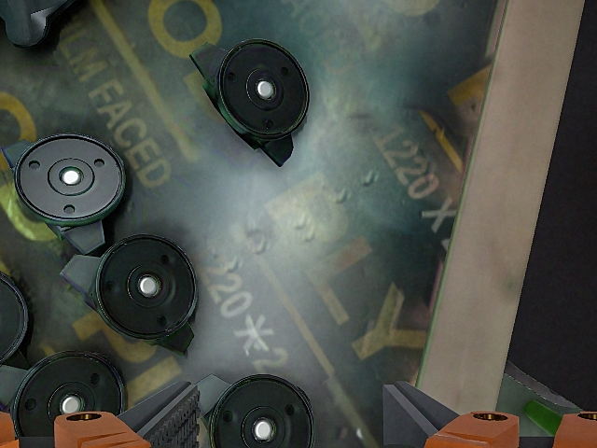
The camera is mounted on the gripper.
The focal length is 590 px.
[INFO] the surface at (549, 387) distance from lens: 56.2 centimetres
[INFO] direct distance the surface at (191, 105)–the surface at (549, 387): 46.1 centimetres
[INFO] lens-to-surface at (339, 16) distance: 27.4 centimetres
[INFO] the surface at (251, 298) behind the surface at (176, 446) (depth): 18.7 centimetres
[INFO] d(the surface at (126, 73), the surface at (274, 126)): 7.5 centimetres
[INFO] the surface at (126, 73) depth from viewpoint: 27.1 centimetres
